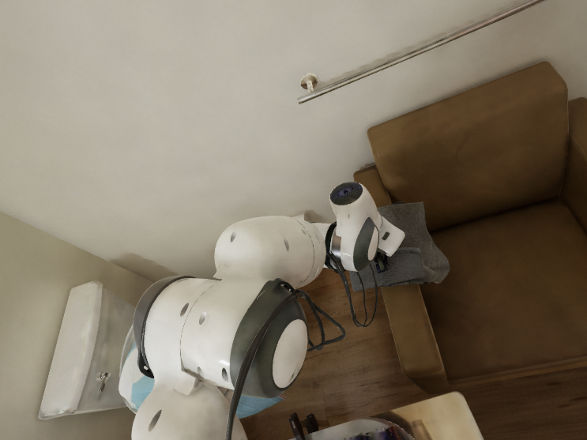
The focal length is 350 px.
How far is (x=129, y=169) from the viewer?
4.076ft

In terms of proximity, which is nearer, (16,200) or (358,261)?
(358,261)

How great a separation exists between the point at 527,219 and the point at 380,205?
1.712ft

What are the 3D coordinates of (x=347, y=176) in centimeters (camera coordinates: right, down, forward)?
(21.4, -17.4, 140.8)

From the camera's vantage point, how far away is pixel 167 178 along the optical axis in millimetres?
1300

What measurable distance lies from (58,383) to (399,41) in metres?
1.580

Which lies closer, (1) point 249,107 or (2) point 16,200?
(1) point 249,107

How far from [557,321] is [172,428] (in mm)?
1159

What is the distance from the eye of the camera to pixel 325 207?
1571 millimetres

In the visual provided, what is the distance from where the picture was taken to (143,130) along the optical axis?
1109 mm

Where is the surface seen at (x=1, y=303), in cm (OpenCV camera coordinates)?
(-103.3, 29.6, 125.6)

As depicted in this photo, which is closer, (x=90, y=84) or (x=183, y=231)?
(x=90, y=84)

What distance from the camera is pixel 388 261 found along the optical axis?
0.968 meters

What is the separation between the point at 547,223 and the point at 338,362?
1.055m

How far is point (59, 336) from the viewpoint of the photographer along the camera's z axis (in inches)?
54.23

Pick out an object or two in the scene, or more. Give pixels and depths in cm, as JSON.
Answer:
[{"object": "toilet tank", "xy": [73, 370], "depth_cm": 126.7}]

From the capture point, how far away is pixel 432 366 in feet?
3.043

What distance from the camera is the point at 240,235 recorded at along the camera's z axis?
423 millimetres
